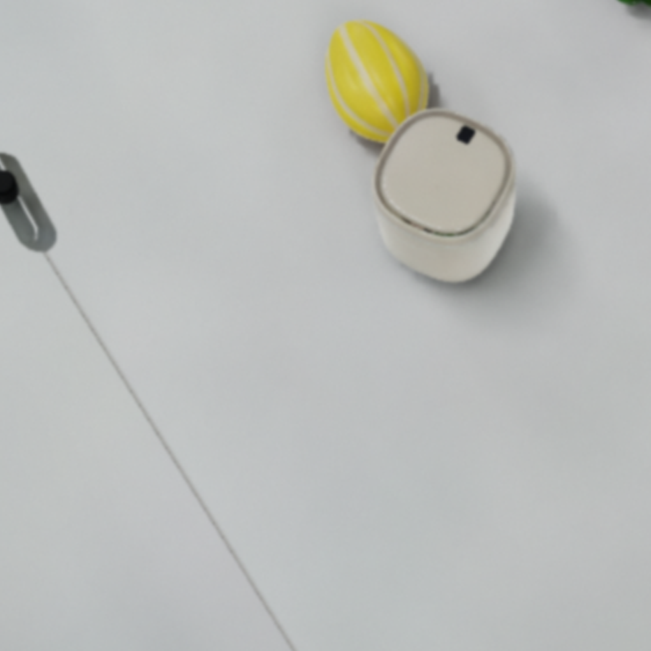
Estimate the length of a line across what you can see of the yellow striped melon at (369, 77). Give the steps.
Actual size ≈ 9.8 cm
Edge pixels: (334, 108), (408, 45)
Apparent size = √((408 - 334)² + (108 - 45)²) = 97 px
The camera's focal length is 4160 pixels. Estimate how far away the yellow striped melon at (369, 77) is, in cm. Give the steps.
Depth = focal length · actual size / apparent size = 4160 · 9.8 / 97 = 420.3 cm
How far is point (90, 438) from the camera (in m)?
4.104
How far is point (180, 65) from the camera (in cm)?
425.8
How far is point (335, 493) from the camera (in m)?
4.096
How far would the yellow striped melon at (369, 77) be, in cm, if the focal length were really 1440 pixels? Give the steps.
Depth = focal length · actual size / apparent size = 1440 · 9.8 / 97 = 145.5 cm
